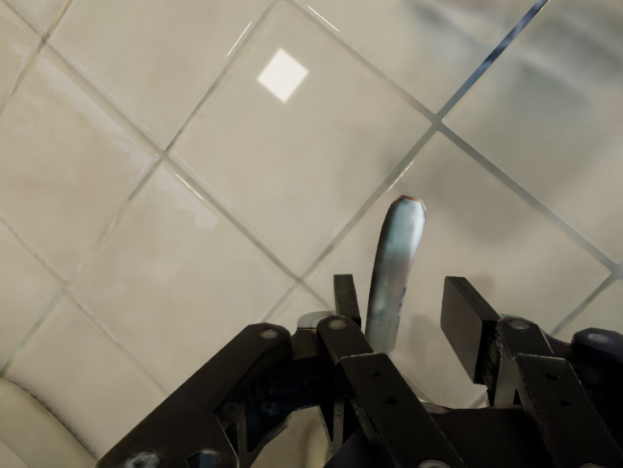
pixel (520, 104) along-axis offset from the gripper tips ... 7.5 centimetres.
forward distance from the fingertips along the tool axis to pixel (616, 183) ... 5.7 centimetres.
end effector lateral offset to pixel (520, 104) ... Right by 7.1 centimetres.
